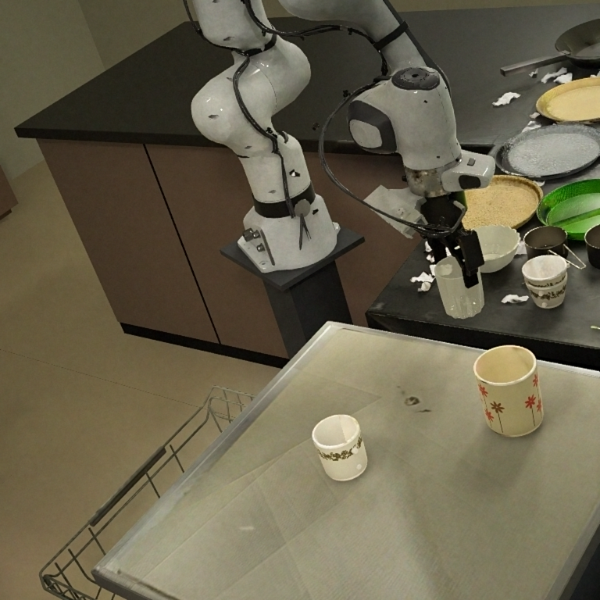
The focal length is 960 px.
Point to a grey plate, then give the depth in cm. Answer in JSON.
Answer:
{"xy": [578, 153], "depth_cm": 192.0}

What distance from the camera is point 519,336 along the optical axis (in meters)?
1.494

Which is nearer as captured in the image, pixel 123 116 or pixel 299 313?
pixel 299 313

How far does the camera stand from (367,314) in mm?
1657

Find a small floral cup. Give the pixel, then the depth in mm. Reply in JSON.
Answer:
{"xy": [348, 447], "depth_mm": 1296}

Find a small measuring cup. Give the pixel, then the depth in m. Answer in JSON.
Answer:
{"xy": [551, 240], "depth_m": 1.671}

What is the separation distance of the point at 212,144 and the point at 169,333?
3.169 ft

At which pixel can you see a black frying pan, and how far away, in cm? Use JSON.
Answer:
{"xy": [583, 53], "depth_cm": 231.9}

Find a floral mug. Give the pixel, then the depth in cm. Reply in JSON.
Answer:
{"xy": [495, 381], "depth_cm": 135.0}

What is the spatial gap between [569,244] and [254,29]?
651 mm

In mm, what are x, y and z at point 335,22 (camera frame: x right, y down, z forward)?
(112, -877, 3039)

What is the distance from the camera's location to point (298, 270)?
1.808 metres

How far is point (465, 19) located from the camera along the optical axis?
2742 millimetres

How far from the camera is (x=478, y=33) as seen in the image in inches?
103.42

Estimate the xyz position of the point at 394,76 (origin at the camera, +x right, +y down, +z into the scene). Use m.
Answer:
(0.135, -0.322, 1.383)

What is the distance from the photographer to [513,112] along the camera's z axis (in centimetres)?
215.6

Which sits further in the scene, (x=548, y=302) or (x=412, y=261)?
(x=412, y=261)

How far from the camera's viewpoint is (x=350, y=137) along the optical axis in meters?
2.281

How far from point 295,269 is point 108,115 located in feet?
4.257

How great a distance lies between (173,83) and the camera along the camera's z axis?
2.963 m

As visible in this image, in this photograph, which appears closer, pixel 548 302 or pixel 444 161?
pixel 444 161

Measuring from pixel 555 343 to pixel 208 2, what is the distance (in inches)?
30.40
